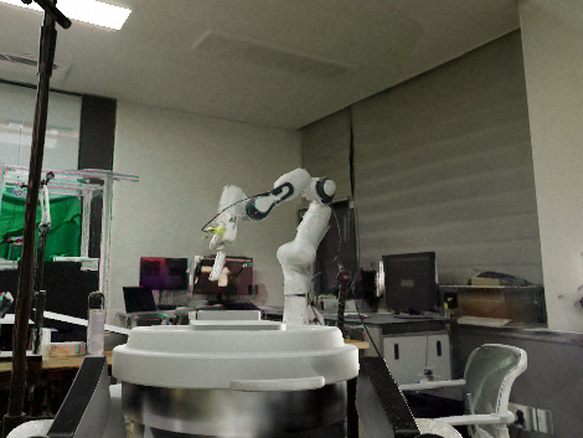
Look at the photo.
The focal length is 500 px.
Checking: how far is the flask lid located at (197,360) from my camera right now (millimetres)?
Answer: 142 millimeters
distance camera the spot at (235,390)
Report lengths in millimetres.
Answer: 140 millimeters
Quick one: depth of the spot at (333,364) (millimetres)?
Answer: 157 millimeters
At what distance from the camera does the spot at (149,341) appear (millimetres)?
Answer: 156 millimeters
